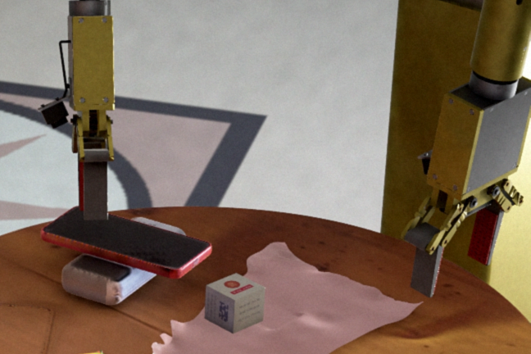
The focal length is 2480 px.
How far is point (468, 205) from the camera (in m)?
2.255
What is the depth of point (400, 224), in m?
2.740
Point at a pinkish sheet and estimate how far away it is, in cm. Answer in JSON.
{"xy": [303, 320], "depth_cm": 247.3}
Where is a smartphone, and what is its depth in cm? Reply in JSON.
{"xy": [142, 240], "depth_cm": 254.9}
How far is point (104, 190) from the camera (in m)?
2.447
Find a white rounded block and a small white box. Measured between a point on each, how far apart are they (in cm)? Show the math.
White rounded block: pixel (93, 285), depth ≈ 250.0 cm
Small white box: pixel (238, 299), depth ≈ 244.1 cm
Difference in the image plane ≈ 14.4 cm
Depth difference = 250.0 − 244.1 = 5.9 cm
Straight-line distance = √(difference in the image plane² + depth difference²) = √(14.4² + 5.9²) = 15.6 cm
